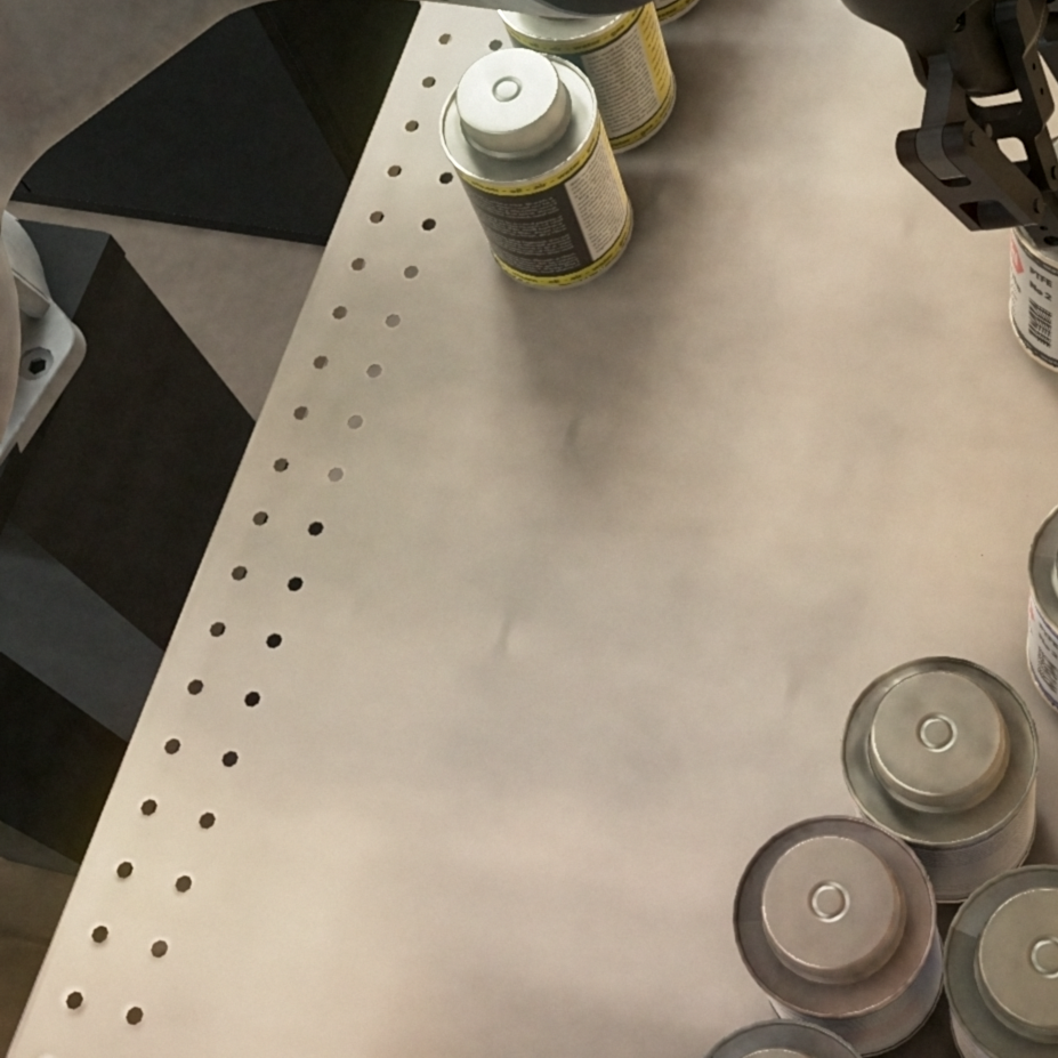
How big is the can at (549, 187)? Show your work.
Actual size ≈ 10.9 cm
Endpoints: (488, 54), (592, 279)
Size in pixels = √((592 - 488)² + (279 - 54)²) = 248 px
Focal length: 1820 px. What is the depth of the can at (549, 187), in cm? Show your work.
Distance from the camera = focal length · actual size / size in pixels = 1820 · 10.9 / 248 = 80.0 cm
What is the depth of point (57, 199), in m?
2.31
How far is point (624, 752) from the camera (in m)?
0.70
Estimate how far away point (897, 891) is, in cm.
57.4
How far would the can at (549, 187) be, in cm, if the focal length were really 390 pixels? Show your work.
Distance from the camera = focal length · actual size / size in pixels = 390 · 10.9 / 248 = 17.1 cm
